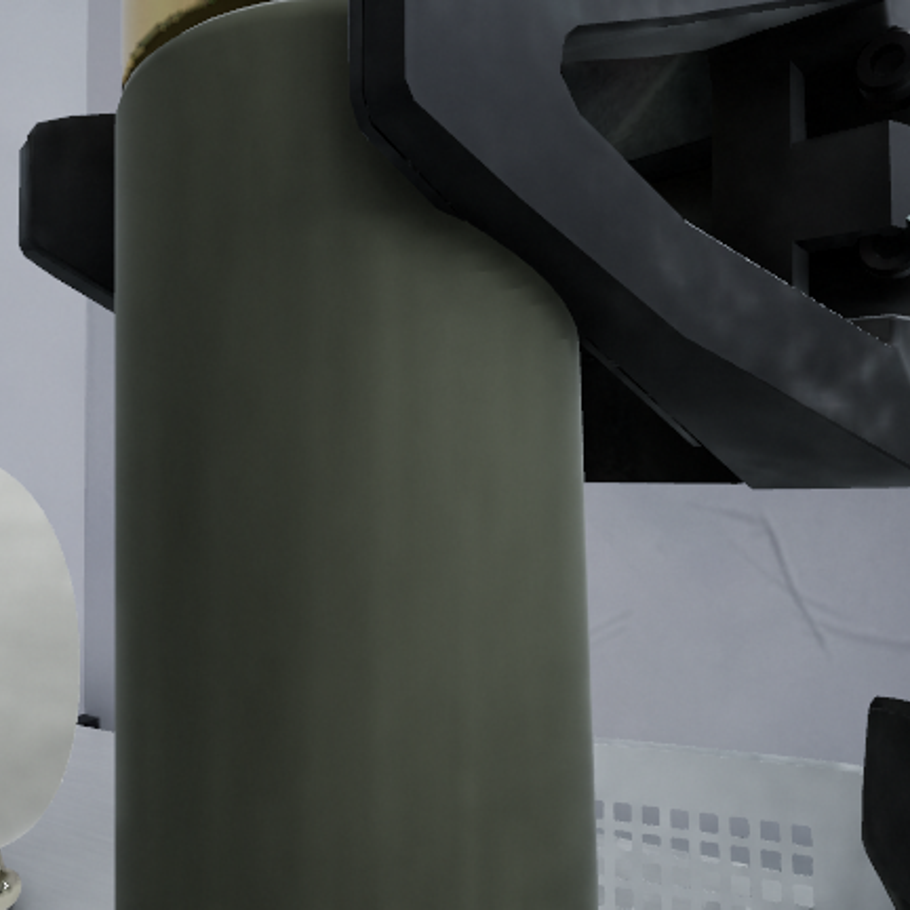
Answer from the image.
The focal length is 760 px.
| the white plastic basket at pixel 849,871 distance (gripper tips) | 391mm |
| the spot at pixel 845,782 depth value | 355mm |
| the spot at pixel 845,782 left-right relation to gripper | right |
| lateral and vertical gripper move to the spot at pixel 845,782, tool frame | 228mm right / 152mm down |
